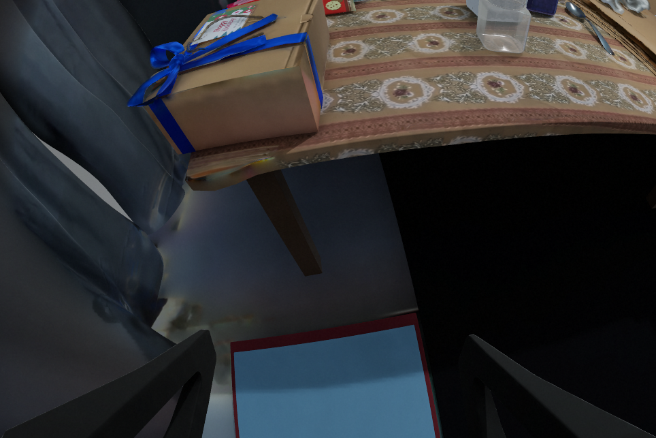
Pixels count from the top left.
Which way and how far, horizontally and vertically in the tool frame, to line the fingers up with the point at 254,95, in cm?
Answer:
Left by 8.1 cm / up by 7.4 cm.
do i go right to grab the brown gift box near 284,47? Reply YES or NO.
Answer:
NO.
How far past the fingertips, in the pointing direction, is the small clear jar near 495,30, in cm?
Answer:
35.0 cm.
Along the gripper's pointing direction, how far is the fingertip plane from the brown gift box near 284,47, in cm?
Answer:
25.7 cm.
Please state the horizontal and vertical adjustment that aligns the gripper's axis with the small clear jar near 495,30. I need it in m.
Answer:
Right by 0.198 m / up by 0.172 m.
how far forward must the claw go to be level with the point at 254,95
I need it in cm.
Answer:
23.9 cm.
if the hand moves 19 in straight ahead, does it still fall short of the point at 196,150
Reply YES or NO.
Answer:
NO.
